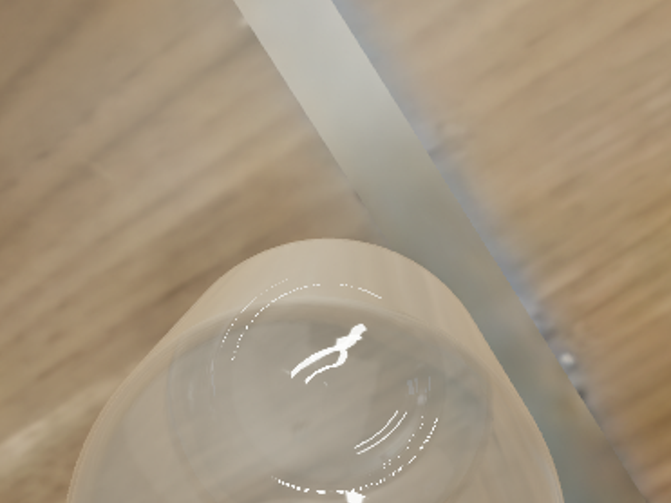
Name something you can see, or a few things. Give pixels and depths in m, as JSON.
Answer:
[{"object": "clear bottle", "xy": [236, 456], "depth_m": 0.117}]

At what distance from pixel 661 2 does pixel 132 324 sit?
0.122 m

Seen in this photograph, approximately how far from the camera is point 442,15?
22.4 cm

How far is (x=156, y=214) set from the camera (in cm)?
22.9

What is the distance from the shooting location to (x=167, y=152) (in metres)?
0.227

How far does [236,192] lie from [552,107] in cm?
6.5

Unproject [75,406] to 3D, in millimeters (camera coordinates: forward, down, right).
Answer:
(233, 32, -54)

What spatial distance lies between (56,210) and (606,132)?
11.1 cm

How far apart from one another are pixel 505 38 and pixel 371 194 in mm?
40

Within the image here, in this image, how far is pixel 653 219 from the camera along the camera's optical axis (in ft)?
0.745

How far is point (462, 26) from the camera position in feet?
0.735

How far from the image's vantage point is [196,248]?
0.229 m

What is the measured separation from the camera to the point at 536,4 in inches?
8.79

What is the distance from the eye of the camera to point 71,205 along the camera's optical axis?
0.751 feet

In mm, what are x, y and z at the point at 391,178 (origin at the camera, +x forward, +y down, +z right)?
(227, -15, 11)
